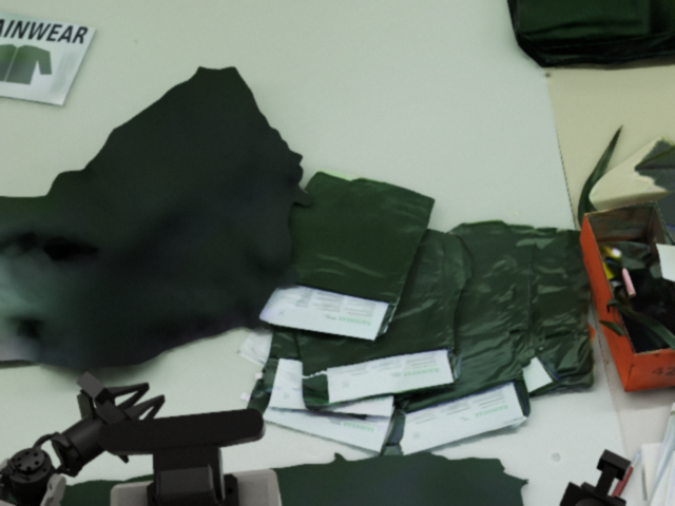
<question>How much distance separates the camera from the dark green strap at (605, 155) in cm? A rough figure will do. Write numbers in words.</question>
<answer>Two hundred fifty-three centimetres.</answer>
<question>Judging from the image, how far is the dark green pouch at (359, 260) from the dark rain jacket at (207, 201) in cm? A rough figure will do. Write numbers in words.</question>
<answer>Thirty centimetres.</answer>
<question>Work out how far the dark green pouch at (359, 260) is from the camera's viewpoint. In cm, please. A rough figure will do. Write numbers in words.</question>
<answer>Two hundred thirty-eight centimetres.</answer>
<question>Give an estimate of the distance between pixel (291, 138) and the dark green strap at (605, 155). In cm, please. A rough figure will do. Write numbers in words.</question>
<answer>Sixty-one centimetres.</answer>
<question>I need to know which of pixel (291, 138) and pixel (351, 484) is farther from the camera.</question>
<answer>Pixel (291, 138).</answer>
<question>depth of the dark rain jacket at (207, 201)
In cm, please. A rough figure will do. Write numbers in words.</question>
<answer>Two hundred forty-two centimetres.</answer>
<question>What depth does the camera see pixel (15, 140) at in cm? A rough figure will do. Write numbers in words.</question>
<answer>Two hundred sixty-two centimetres.</answer>
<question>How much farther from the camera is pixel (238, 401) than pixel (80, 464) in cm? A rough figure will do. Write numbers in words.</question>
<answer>Forty-one centimetres.</answer>
